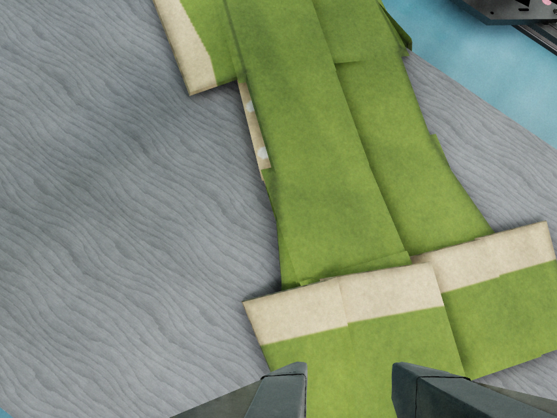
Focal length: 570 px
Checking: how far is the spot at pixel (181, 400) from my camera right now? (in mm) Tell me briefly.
316 mm or so.

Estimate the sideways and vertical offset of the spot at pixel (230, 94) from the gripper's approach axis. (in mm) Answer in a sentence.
To line the gripper up with the spot at pixel (230, 94) in its own frame, it should move 65 mm left and 57 mm up.

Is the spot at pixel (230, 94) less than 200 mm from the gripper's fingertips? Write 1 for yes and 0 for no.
0

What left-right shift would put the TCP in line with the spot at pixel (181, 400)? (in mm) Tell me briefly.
Looks like 81 mm left.

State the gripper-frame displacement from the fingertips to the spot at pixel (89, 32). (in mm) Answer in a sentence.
The spot at pixel (89, 32) is 162 mm left, 99 mm up and 268 mm forward.

